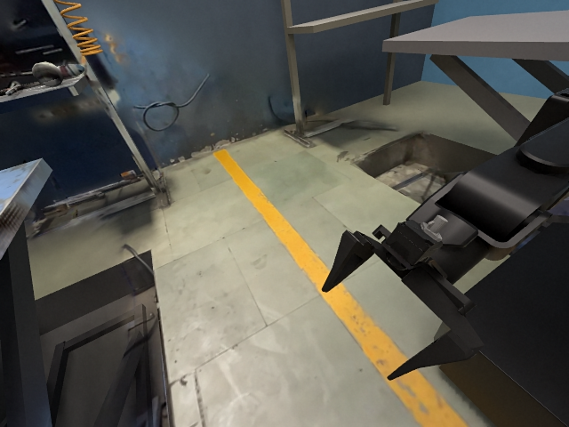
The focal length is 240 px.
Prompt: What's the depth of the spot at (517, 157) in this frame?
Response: 9.2 inches

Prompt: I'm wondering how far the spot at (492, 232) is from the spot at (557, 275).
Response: 27.7 inches

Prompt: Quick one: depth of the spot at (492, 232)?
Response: 8.4 inches

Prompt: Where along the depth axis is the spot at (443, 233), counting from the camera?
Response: 8.5 inches

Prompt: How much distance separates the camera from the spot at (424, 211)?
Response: 9.3 inches

